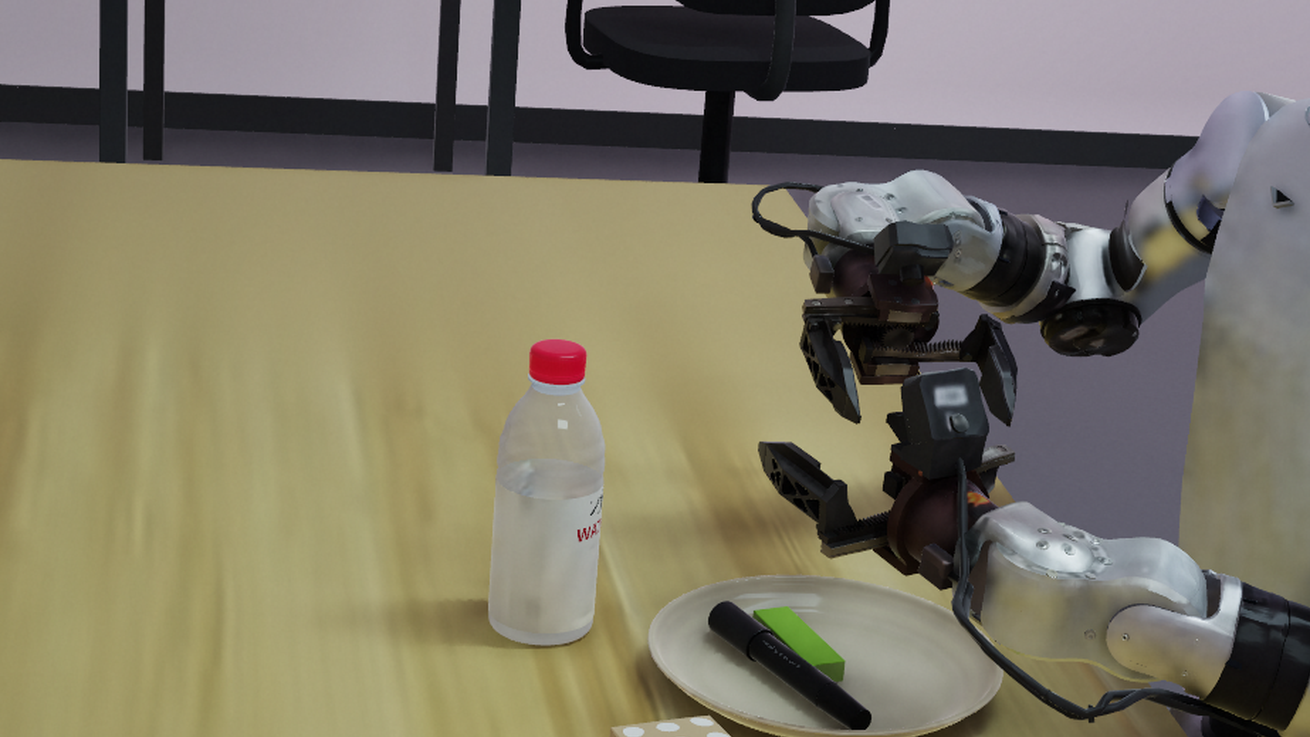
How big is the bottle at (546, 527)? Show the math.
Actual span ≈ 14.9 cm
Endpoints: (539, 644), (555, 384)
Span in pixels = √((555 − 539)² + (644 − 384)²) = 260 px
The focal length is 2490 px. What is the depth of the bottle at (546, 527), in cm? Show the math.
Depth = focal length × actual span ÷ span in pixels = 2490 × 14.9 ÷ 260 = 142.7 cm
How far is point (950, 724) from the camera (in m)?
1.314
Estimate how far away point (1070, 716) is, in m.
1.122
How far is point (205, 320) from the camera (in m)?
1.867
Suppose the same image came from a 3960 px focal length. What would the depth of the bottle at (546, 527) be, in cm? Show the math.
Depth = focal length × actual span ÷ span in pixels = 3960 × 14.9 ÷ 260 = 226.9 cm
